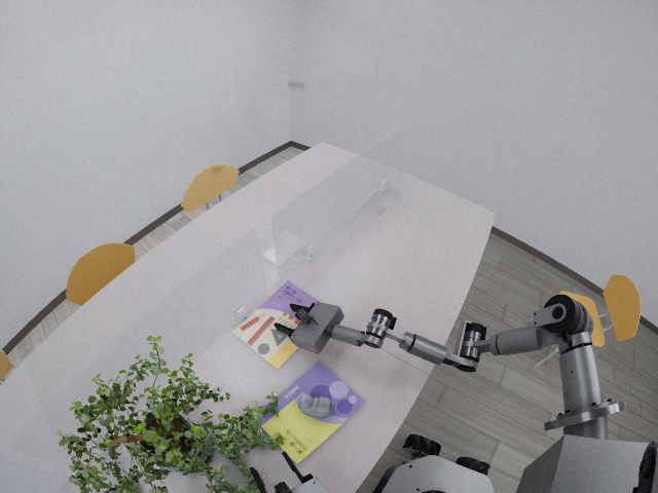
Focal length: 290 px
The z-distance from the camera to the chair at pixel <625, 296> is 1104 mm.
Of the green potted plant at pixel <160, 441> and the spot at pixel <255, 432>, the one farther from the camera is the spot at pixel <255, 432>.
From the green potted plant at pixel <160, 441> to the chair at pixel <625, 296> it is 2227 mm.
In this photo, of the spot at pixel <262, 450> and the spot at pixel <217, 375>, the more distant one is the spot at pixel <217, 375>.
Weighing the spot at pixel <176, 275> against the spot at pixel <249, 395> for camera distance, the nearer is the spot at pixel <249, 395>.
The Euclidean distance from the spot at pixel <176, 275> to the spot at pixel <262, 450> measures 693 mm.
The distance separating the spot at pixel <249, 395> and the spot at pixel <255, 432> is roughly 194 mm.
